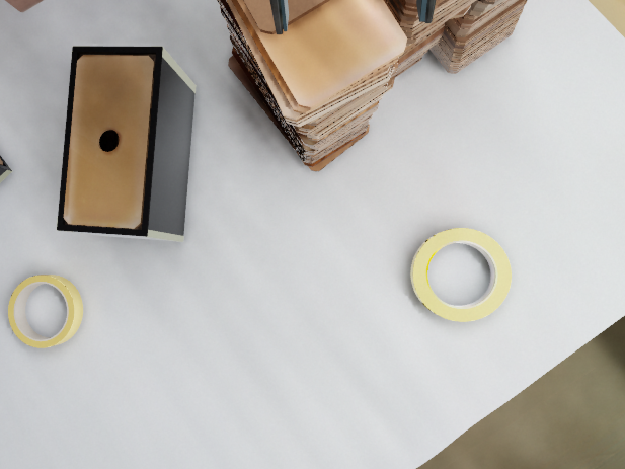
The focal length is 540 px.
The 3D distance between the panel at [103, 184] and the yellow tape roll at [13, 316] comes to 262 mm.
From the look of it, the panel at [103, 184] is 585 mm from the camera.
In this image, the depth of point [24, 124] is roughly 734 mm.
